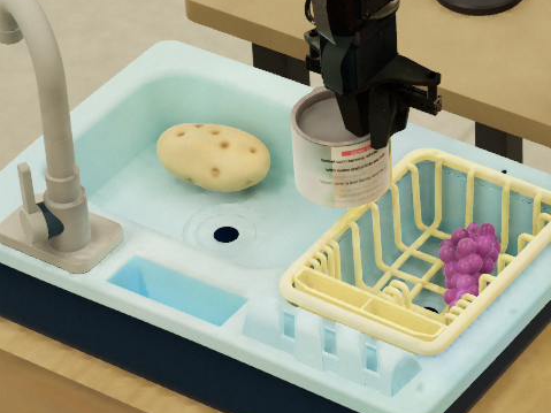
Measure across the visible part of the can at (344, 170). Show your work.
Physical size ≈ 6.6 cm
Opposite edges: (293, 164), (392, 176)
Size in pixels = √((392 − 293)² + (176 − 164)²) = 100 px
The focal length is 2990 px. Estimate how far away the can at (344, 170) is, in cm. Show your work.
Depth = focal length × physical size ÷ size in pixels = 2990 × 6.6 ÷ 100 = 197.3 cm
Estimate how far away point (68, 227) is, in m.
1.973
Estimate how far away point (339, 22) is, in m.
1.861
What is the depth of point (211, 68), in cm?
215.8
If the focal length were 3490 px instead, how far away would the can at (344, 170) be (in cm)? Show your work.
Depth = focal length × physical size ÷ size in pixels = 3490 × 6.6 ÷ 100 = 230.3 cm
